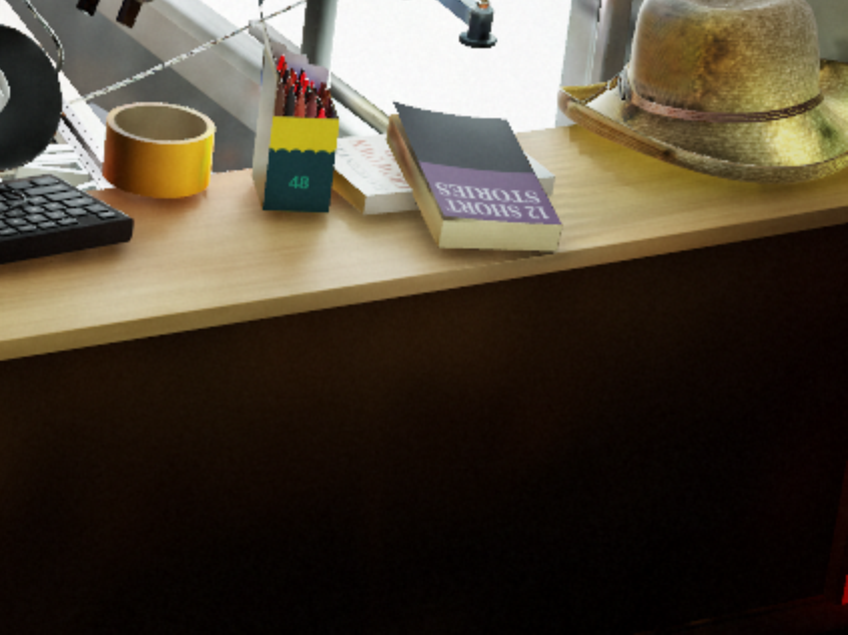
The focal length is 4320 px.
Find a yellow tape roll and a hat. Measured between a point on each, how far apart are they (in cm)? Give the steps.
Yellow tape roll: at (143, 161), depth ≈ 354.9 cm
Hat: at (748, 49), depth ≈ 372.8 cm
Difference across the image ≈ 52.9 cm
Depth difference = 372.8 − 354.9 = 17.9 cm
Distance = √(difference across the image² + depth difference²) = √(52.9² + 17.9²) = 55.8 cm
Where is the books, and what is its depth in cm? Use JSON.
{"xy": [448, 155], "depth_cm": 358.8}
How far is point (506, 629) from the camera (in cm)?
375.6
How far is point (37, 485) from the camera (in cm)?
343.1
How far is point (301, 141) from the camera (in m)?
3.54
